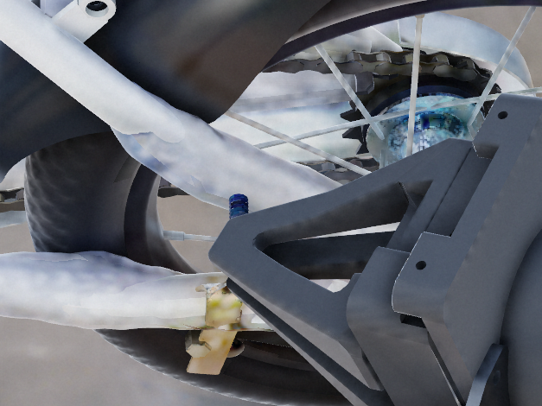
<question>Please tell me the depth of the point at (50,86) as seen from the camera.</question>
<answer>518 millimetres.</answer>
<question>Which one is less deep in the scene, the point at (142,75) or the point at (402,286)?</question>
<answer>The point at (402,286).</answer>
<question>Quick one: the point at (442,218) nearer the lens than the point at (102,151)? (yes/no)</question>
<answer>Yes.</answer>
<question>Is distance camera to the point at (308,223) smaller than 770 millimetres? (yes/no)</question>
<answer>Yes.</answer>
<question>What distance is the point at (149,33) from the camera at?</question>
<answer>493 millimetres.</answer>
